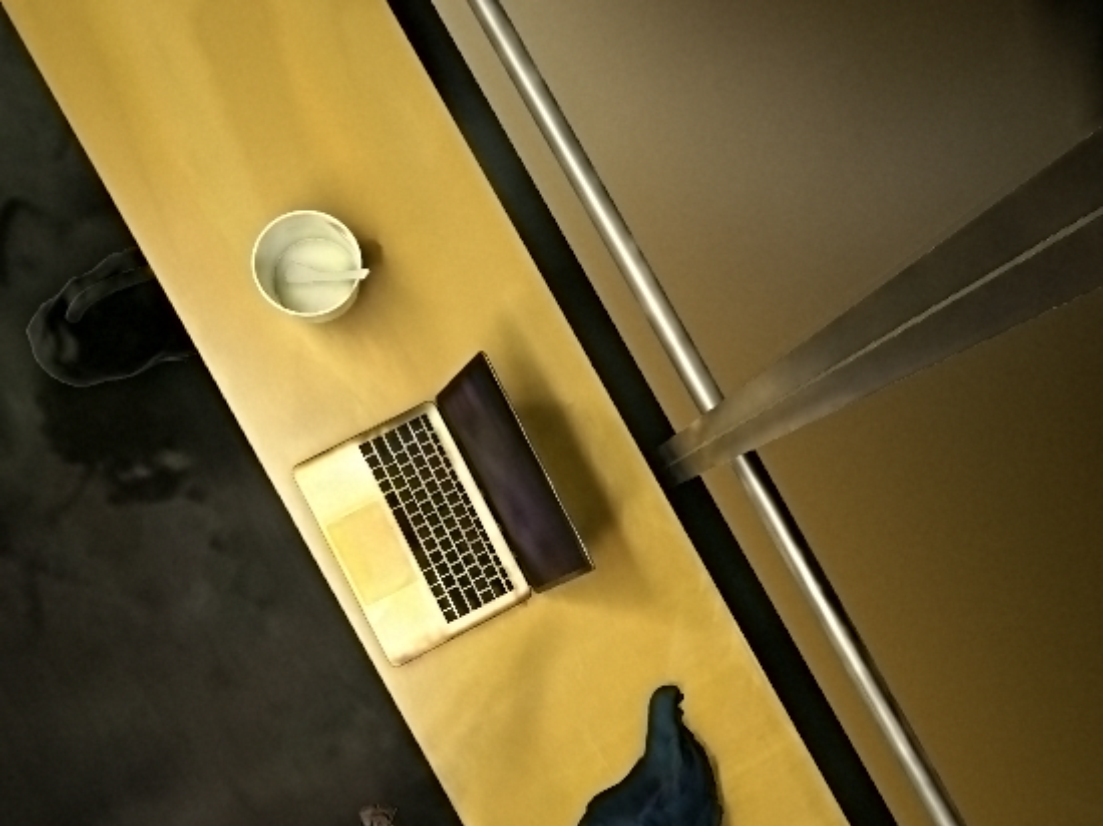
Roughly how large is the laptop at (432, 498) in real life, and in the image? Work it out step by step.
True span ~ 30.3 cm
Opposite edges: (391, 418), (494, 617)
Span in the image = sqrt((494 - 391)**2 + (617 - 418)**2) = 224 px
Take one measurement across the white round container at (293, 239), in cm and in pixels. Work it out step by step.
True span ~ 14.5 cm
Opposite edges: (306, 211), (306, 320)
Span in the image = 320 - 211 = 109 px
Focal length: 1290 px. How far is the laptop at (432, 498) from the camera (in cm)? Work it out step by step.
Depth = focal length * true span / span in the image = 1290 * 30.3 / 224 = 174.5 cm
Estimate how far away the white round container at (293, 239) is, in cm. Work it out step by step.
Depth = focal length * true span / span in the image = 1290 * 14.5 / 109 = 171.6 cm
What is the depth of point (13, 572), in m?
2.385
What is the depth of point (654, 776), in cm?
173.2
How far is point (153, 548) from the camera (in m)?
2.420
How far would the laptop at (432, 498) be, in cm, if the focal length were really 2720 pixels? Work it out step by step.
Depth = focal length * true span / span in the image = 2720 * 30.3 / 224 = 367.9 cm
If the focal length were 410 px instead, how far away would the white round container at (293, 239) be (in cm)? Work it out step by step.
Depth = focal length * true span / span in the image = 410 * 14.5 / 109 = 54.5 cm
